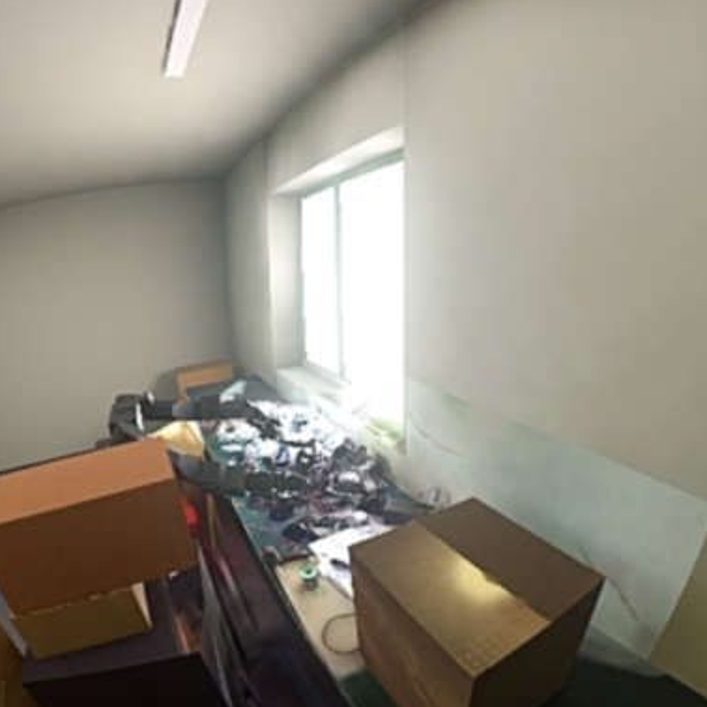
[request] Say the depth of the spot at [152, 75]. A rough figure will do. Write numbers in words.
[reply] One hundred sixty-five centimetres
[request] does the camera sit more than 30 centimetres from the flat carton at [47, 627]
[reply] Yes
[request] Need the closer of the spot at [539, 700] and the spot at [447, 217] to the camera.
[reply] The spot at [539, 700]
[request] camera to the spot at [169, 27] longer than camera to the brown cardboard carton at [115, 496]?
[reply] Yes
[request] Compute the depth of the spot at [500, 75] in camera coordinates. A rough figure will do. Write numbers in words.
[reply] One hundred centimetres
[request] Is the spot at [272, 562] less than 60 centimetres from the camera?
[reply] No
[request] So how far is the spot at [447, 217] from the brown cardboard carton at [115, 496]? A rough figure will do. Write numbers in words.
[reply] One hundred twenty-two centimetres
[request] Measure the spot at [500, 75] to the flat carton at [47, 627], straight line. A rough figure will do. Write numbers in words.
[reply] One hundred ninety-two centimetres
